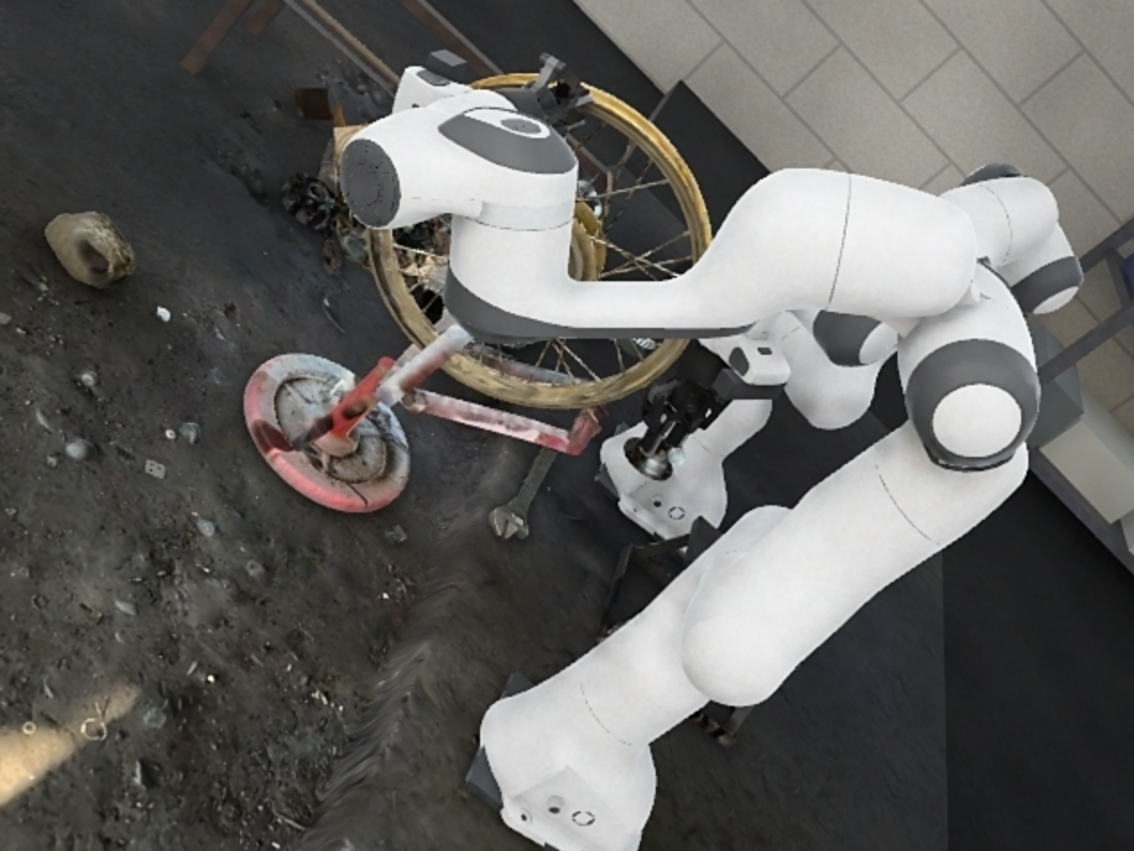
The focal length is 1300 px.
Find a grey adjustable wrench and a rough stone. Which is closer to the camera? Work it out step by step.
Grey adjustable wrench: pixel (511, 520), depth ≈ 160.1 cm
Rough stone: pixel (94, 258), depth ≈ 139.5 cm
Compare the depths: 139.5 < 160.1
Closer: rough stone
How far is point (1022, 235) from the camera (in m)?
1.611
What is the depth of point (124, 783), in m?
1.106
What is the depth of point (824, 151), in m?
3.243
